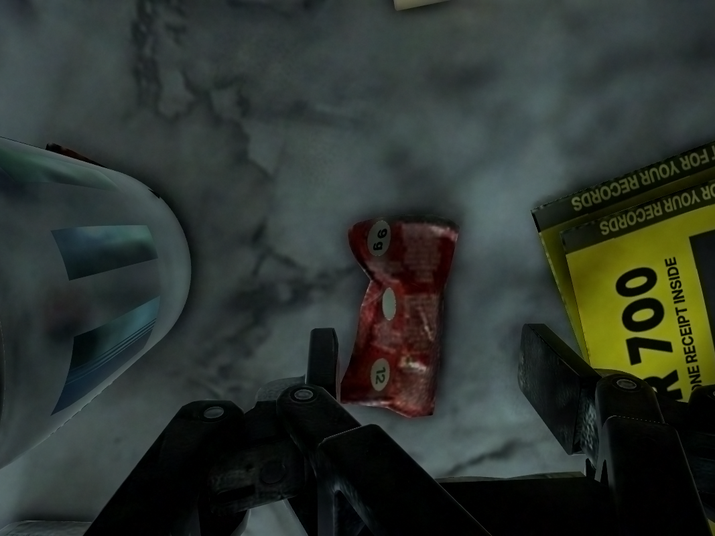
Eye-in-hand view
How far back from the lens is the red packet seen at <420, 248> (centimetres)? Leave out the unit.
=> 17.0
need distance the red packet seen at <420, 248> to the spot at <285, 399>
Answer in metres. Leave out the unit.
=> 0.075
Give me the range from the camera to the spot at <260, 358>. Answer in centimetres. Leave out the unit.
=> 18.4
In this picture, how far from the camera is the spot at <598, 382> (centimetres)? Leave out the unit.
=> 12.3
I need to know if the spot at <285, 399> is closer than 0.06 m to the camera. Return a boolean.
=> False
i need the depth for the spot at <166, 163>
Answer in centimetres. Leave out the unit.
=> 17.8
